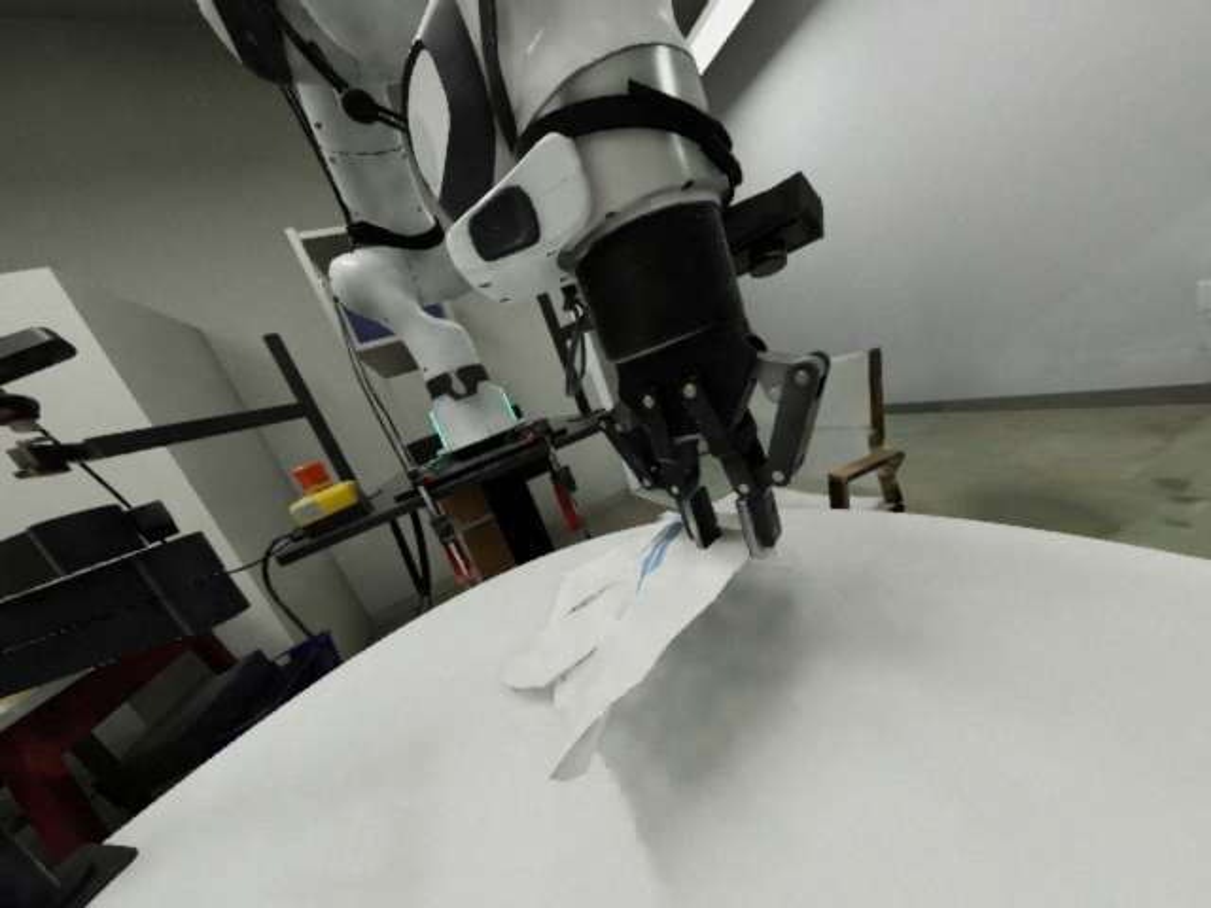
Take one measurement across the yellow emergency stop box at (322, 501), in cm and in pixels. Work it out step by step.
Actual span ≈ 7.1 cm
Opposite edges: (316, 486), (334, 529)
Span in the image = sqrt((334 - 316)^2 + (529 - 486)^2) = 47 px
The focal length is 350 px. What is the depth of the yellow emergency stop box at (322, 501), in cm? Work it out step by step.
Distance from the camera = focal length * actual span / span in the image = 350 * 7.1 / 47 = 52.9 cm
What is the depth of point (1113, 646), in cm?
18.8
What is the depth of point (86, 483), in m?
1.110
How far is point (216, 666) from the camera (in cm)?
119.7
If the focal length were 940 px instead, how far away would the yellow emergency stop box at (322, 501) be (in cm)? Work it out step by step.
Distance from the camera = focal length * actual span / span in the image = 940 * 7.1 / 47 = 142.0 cm
